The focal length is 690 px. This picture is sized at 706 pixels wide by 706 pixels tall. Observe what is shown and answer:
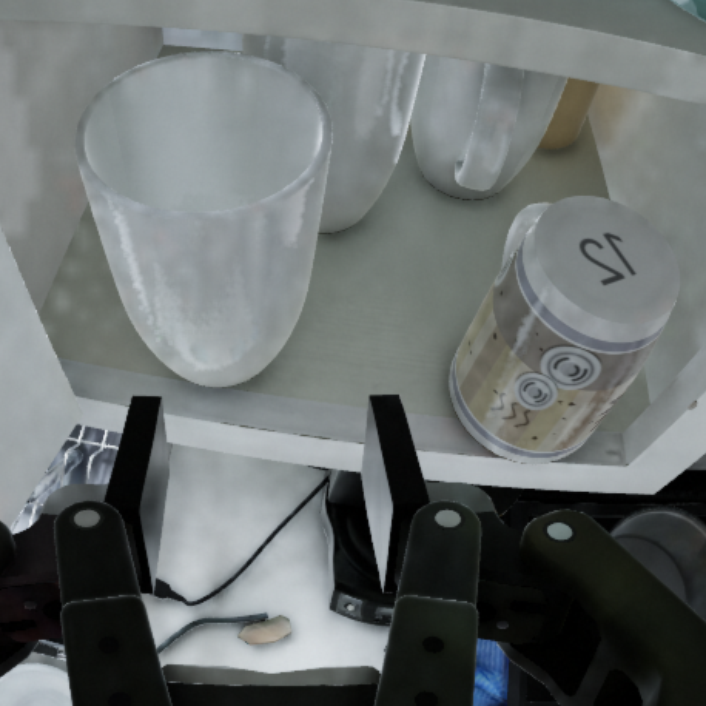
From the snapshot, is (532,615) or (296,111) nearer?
(532,615)

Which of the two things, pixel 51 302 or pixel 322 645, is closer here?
pixel 51 302

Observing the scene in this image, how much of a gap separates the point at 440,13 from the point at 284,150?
12.3cm

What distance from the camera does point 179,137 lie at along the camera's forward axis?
11.33 inches

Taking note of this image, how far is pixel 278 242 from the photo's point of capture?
237 millimetres

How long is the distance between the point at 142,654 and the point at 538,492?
0.861 meters

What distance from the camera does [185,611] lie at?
0.753 metres

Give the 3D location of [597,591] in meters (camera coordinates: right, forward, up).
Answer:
(0.037, 0.095, -0.036)

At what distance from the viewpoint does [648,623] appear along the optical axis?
0.088 metres

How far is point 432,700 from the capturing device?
0.243 ft

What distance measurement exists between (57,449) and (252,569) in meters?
0.528

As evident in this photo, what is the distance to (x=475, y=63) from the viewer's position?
328 millimetres

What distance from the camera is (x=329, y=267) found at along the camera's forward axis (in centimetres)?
39.1

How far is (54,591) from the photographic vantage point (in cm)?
9.8

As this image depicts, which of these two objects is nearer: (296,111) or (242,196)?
(296,111)

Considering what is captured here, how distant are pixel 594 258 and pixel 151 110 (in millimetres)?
195

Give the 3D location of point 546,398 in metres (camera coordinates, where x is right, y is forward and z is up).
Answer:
(0.084, 0.290, -0.021)
